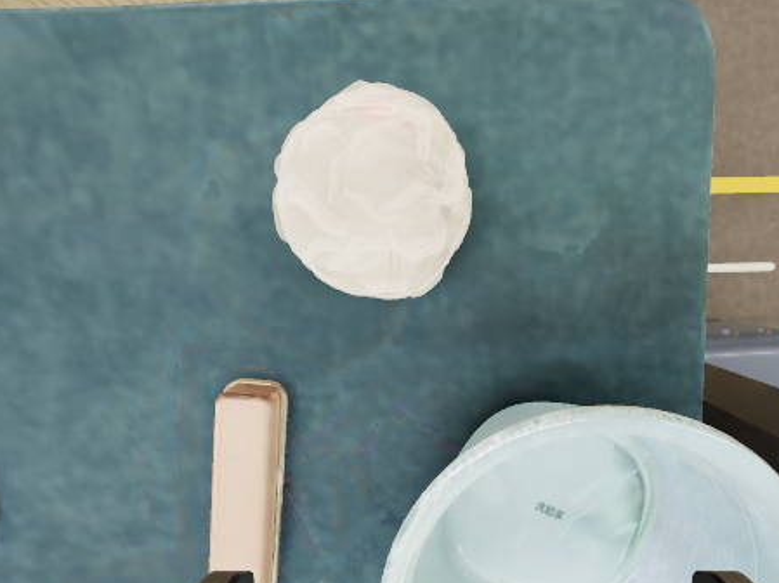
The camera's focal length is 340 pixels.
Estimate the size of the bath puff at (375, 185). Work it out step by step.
Actual size ≈ 12.0 cm
Edges: (327, 282), (420, 97)
Size in pixels = √((420 - 327)² + (282 - 97)²) = 207 px
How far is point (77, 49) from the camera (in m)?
0.258
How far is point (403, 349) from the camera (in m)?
0.276
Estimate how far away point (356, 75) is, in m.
0.258
